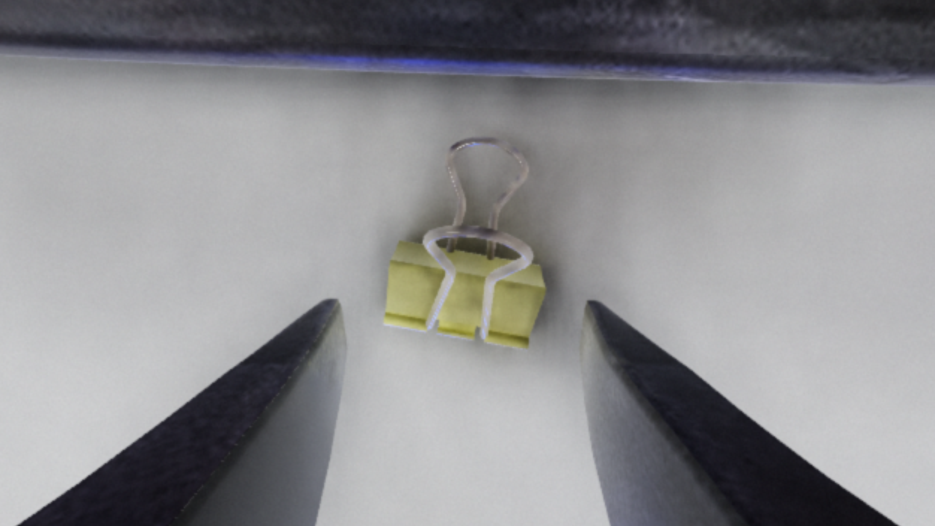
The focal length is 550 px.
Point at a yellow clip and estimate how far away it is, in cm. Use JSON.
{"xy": [468, 287], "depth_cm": 9.2}
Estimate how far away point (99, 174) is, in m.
0.10
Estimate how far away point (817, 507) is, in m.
0.04
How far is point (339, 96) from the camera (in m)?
0.10
